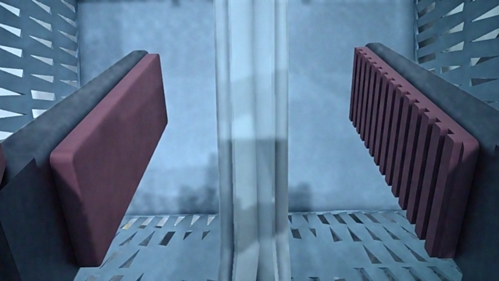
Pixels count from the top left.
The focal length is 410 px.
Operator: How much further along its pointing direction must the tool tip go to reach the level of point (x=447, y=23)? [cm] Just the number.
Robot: 24.2
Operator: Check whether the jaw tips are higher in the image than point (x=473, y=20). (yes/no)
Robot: No
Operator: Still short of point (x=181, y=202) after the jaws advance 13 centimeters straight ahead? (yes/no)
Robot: Yes
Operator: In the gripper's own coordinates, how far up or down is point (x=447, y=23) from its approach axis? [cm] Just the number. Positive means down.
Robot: 2.4
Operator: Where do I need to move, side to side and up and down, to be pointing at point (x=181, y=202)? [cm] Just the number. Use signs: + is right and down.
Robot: (-7.0, 19.7)
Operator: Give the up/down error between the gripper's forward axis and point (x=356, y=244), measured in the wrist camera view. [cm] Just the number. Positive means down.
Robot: 17.7
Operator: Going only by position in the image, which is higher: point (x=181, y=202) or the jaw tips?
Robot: The jaw tips
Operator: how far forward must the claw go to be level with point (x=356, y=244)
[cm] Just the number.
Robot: 14.7
